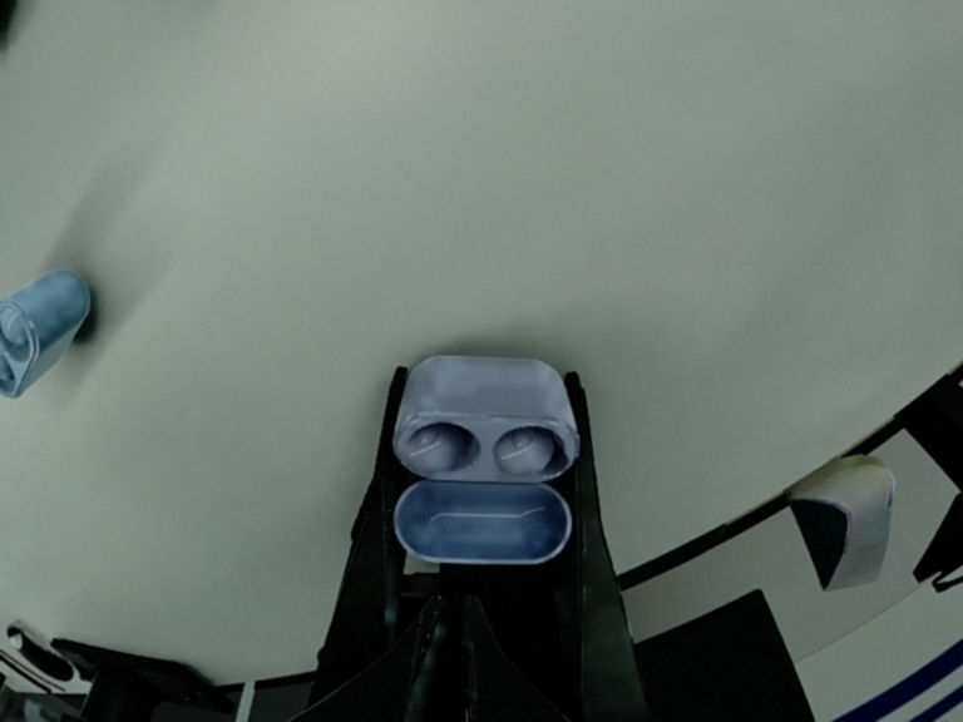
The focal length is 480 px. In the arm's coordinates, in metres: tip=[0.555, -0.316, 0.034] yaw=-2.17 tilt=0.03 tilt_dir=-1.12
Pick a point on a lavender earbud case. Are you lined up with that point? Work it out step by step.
Lavender earbud case: pixel (465, 515)
Spot straight below the gripper: (453, 562)
Error right in the image ≈ 0.004 m
Error up in the image ≈ 0.001 m
Image right, in the arm's axes = (cos(yaw), sin(yaw)) = (cos(-2.17), sin(-2.17)) = (-0.564, -0.826)
Image up, in the arm's axes = (-sin(yaw), cos(yaw)) = (0.826, -0.564)
Move = error right · image right + error up · image up = 0.004 · (-0.564, -0.826) + 0.001 · (0.826, -0.564) = (-0.001, -0.004) m
Goal = tip + move = (0.555, -0.316) + (-0.001, -0.004) = (0.554, -0.320) m
Distance to move = √((-0.001)² + (-0.004)²) = 0.004 m
Lined up (within 0.02 m)? 0.004 < 0.02, so yes
